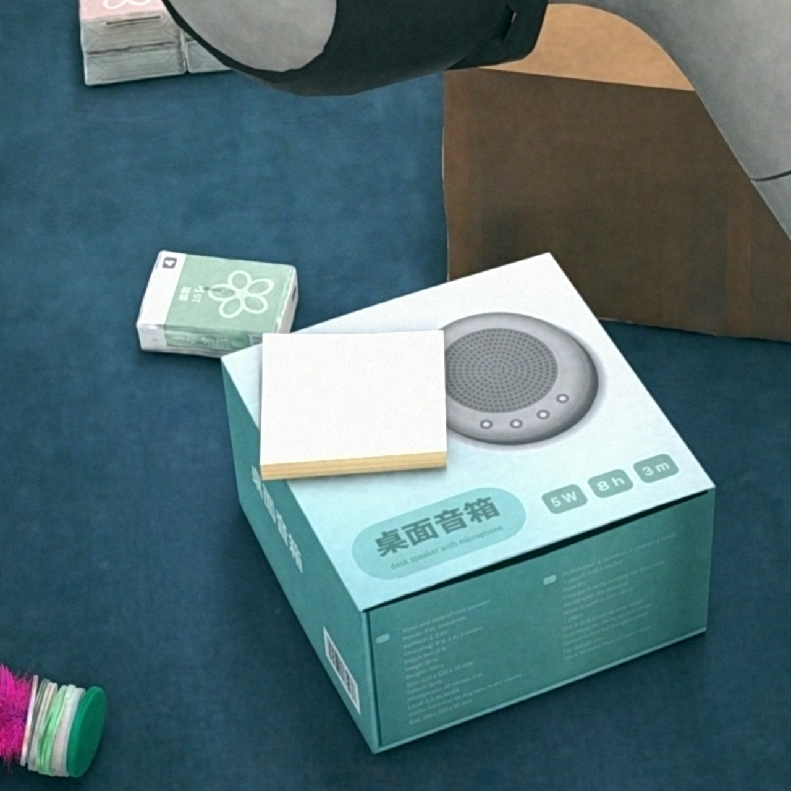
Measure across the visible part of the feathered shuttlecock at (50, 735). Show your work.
True size ≈ 3.8 cm
Opposite edges: (48, 774), (53, 683)
Apparent size = √((53 - 48)² + (774 - 683)²) = 91 px
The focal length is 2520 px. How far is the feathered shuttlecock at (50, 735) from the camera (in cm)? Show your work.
Depth = focal length × true size / apparent size = 2520 × 3.8 / 91 = 105.2 cm
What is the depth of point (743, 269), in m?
1.208
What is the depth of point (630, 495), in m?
1.041
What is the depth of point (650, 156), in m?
1.171
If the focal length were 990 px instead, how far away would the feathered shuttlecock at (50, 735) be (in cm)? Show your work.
Depth = focal length × true size / apparent size = 990 × 3.8 / 91 = 41.3 cm
